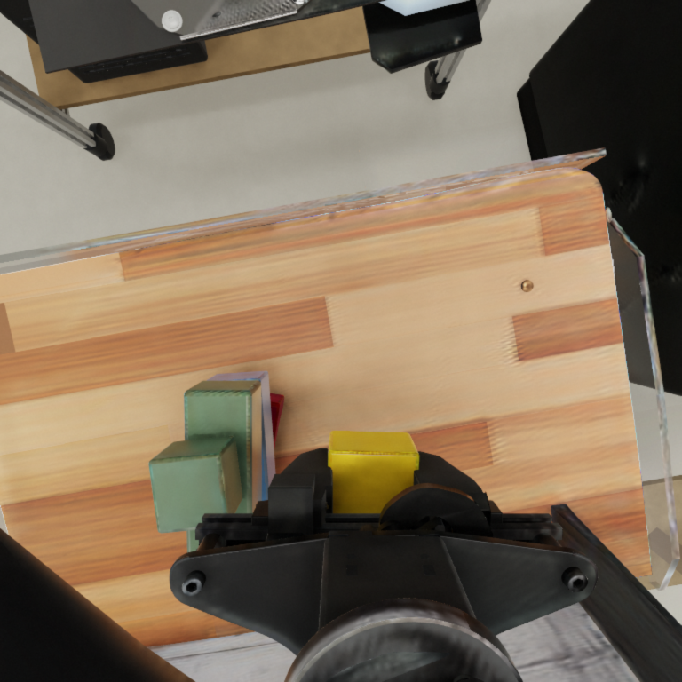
> What's the distance from my viewpoint to the green cube at (196,479)?
a: 41.5 cm
b: 9.9 cm
c: 20.3 cm
c: 20.3 cm
> If I'm looking through this camera, how far away is the green block at (228,406)?
a: 23.1 cm
b: 46.6 cm
a: 23.1 cm
> Next, the distance between the green block at (228,406) and the green cube at (196,479).
a: 7.2 cm
b: 3.8 cm
c: 2.0 cm
d: 13.8 cm
b: 3.8 cm
> i need the depth for the spot at pixel (332,277)
a: 20.7 cm
b: 31.4 cm
b: 31.4 cm
> Tell me the distance from the viewpoint to the spot at pixel (363,429).
a: 32.2 cm
b: 7.3 cm
c: 3.5 cm
d: 15.3 cm
a: 32.2 cm
> I want the one farther from the camera, the spot at pixel (432,513) or the spot at pixel (370,390).
a: the spot at pixel (370,390)
b: the spot at pixel (432,513)
a: the spot at pixel (370,390)
> For my depth test, please say which of the spot at pixel (520,554) and the spot at pixel (605,539) is the farther object.
a: the spot at pixel (520,554)
b: the spot at pixel (605,539)
b: the spot at pixel (605,539)
